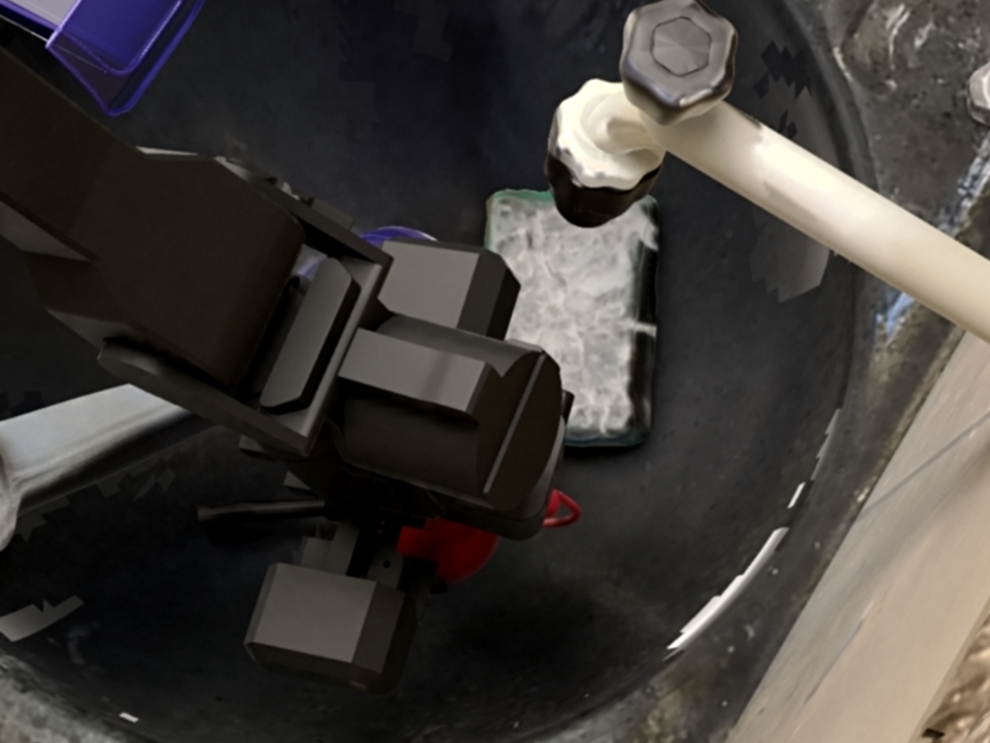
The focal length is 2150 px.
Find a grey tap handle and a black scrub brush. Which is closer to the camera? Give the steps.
Grey tap handle: pixel (674, 71), depth ≈ 54.9 cm
Black scrub brush: pixel (265, 511), depth ≈ 100.1 cm
Depths: 54.9 < 100.1
Answer: grey tap handle
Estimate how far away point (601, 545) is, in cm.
100.5
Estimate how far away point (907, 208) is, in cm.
92.5
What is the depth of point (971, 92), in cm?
92.8
